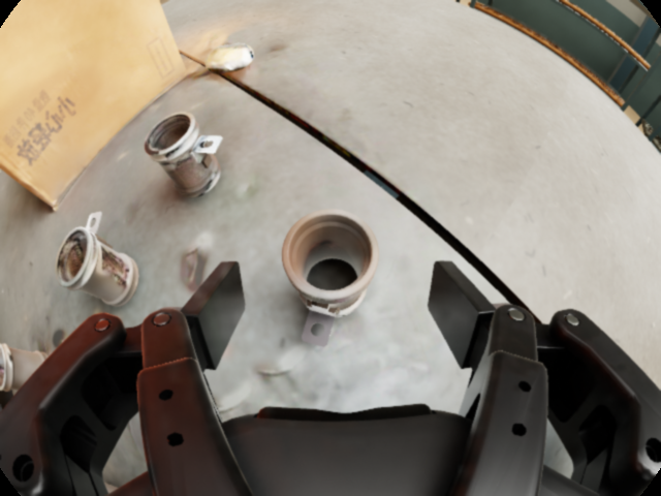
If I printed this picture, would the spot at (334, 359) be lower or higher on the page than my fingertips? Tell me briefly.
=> The spot at (334, 359) is lower in the picture.
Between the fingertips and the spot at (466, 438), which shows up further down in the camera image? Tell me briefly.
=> In the camera image, the spot at (466, 438) appears further down.
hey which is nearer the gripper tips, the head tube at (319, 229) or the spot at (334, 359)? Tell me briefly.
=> The head tube at (319, 229).
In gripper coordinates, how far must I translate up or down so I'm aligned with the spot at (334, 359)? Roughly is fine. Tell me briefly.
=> Go 11cm down.
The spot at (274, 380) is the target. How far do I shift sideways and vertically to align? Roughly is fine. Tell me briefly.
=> Correction is 5cm to the left and 12cm down.
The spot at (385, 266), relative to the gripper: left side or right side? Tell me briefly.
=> Looks like right.
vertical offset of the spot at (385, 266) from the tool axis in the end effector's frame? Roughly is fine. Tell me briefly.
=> Shift 5cm down.
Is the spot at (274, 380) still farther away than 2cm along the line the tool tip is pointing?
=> yes
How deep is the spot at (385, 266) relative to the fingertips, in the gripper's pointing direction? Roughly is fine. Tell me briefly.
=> 11cm ahead.
